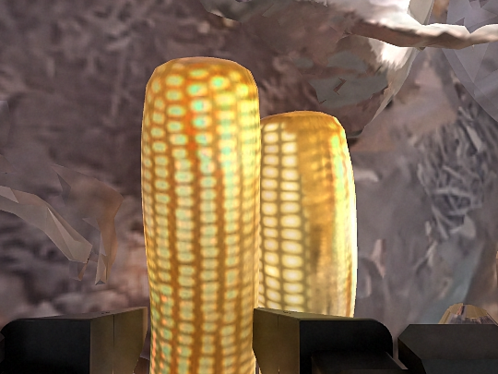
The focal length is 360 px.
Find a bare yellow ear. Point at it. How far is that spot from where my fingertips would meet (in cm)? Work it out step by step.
Where the fingertips would meet: pixel (201, 314), depth ≈ 17.9 cm
Bare yellow ear: pixel (211, 223), depth ≈ 14.7 cm
Ahead = object depth − fingertip depth = 14.7 − 17.9 = -3.2 cm
Right of the fingertips ≈ 0.4 cm
Down from the fingertips ≈ -5.4 cm
Distance = √(ahead² + right² + down²) = √((-3.2)² + 0.4² + (-5.4)²) = 6.3 cm
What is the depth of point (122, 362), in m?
0.138
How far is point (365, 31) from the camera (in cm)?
17.2
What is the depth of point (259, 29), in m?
0.219
